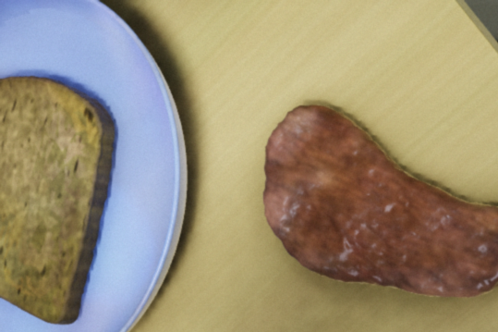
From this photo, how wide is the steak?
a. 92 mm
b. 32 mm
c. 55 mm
c
